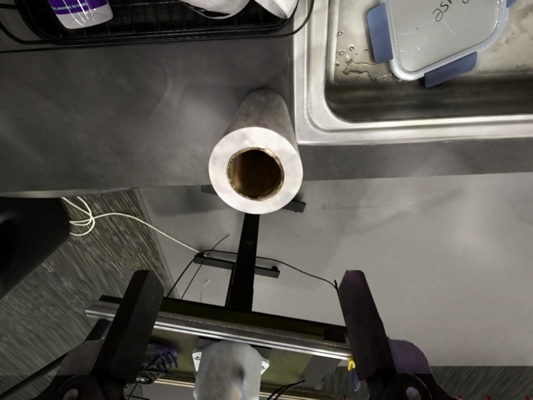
Approach-axis distance from fingertips to the white paper towel roll @ (x=245, y=176), please. Answer in a sentence.
Answer:
It's 0.087 m.
Am I, at my fingertips, closer than 0.11 m to the black dish rack @ (x=212, y=30)? Write 1 for yes and 0 for no.
Answer:
0
how far to the surface at (x=232, y=193) from the fingertips
Tell me briefly.
Answer:
0.064 m.
